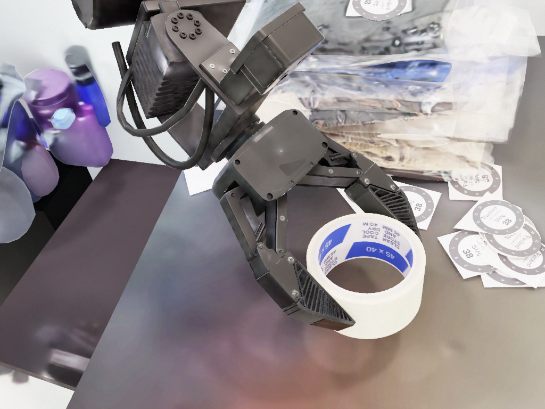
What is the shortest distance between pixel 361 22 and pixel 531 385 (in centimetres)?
37.3

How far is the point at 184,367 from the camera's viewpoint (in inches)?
21.15

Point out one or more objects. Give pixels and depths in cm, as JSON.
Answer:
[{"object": "square white sticker", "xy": [471, 188], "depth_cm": 63.5}, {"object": "packing tape roll", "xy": [388, 305], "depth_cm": 45.0}, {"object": "paper sticker", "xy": [458, 248], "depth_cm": 58.6}]

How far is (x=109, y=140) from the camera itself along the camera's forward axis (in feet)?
3.887

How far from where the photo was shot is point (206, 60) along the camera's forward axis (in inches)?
17.19

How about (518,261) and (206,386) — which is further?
(518,261)

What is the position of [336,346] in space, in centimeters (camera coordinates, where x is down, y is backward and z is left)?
(12.4, -53.6, -5.6)

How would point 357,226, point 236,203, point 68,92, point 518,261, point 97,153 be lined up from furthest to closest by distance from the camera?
point 97,153, point 68,92, point 518,261, point 357,226, point 236,203

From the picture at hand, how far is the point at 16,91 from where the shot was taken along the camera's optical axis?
961 millimetres

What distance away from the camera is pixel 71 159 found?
3.925ft

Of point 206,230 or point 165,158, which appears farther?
point 206,230

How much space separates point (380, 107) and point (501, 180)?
0.148 m

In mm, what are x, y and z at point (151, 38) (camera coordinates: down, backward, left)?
(-123, -456, 89)

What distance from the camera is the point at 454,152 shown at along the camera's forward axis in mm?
649

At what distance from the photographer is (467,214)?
1.996 ft

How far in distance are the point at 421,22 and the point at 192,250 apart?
12.61 inches

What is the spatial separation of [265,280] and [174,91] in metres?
0.166

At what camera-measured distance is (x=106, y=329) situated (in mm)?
571
